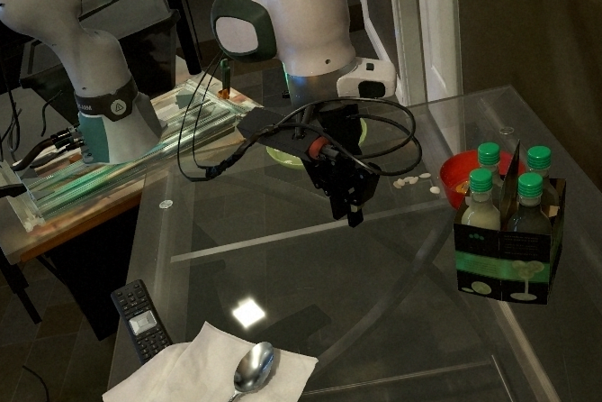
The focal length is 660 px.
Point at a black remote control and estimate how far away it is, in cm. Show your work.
Pixel: (146, 341)
Edges: (126, 328), (158, 314)
Apparent size = √((158 − 126)² + (328 − 314)²) = 35 px
True size ≈ 4.6 cm
Distance = focal length × true size ÷ apparent size = 660 × 4.6 ÷ 35 = 86.7 cm
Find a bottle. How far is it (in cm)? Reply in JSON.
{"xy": [538, 221], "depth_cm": 75.3}
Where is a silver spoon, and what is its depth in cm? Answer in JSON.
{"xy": [250, 371], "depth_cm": 81.1}
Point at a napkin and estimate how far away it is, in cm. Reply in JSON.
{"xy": [133, 398], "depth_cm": 80.9}
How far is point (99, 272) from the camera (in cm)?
203.1
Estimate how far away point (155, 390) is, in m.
0.81
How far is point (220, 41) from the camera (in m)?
0.81
